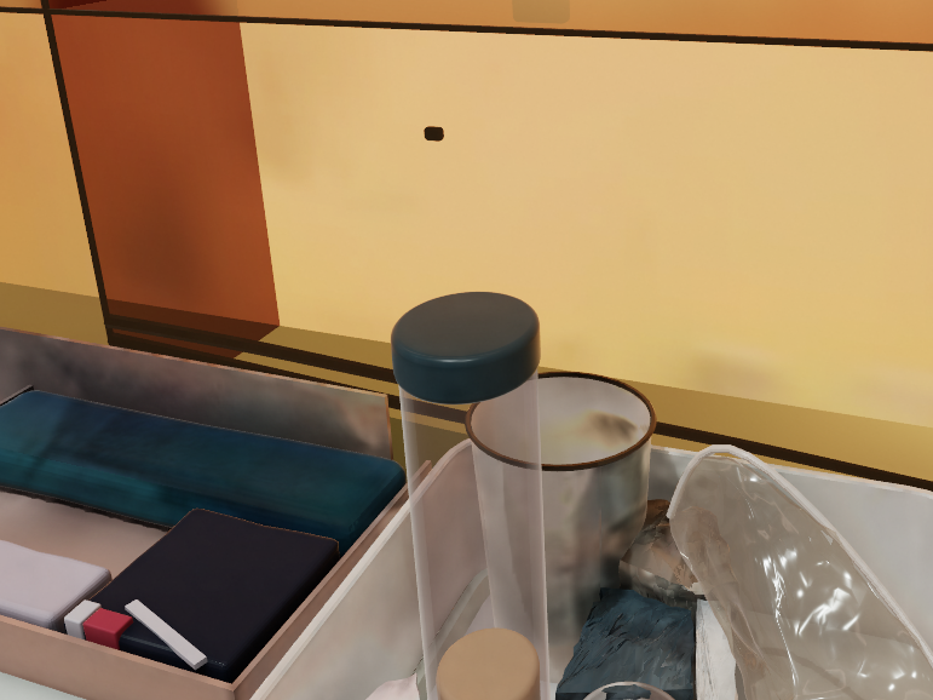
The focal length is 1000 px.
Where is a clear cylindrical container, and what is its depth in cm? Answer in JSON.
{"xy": [464, 538], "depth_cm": 33.5}
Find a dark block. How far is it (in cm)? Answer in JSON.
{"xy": [610, 629], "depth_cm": 40.4}
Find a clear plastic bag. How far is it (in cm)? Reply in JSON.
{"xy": [830, 640], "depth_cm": 32.4}
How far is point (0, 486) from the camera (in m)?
0.604
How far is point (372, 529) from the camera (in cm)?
51.9
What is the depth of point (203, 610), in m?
0.460
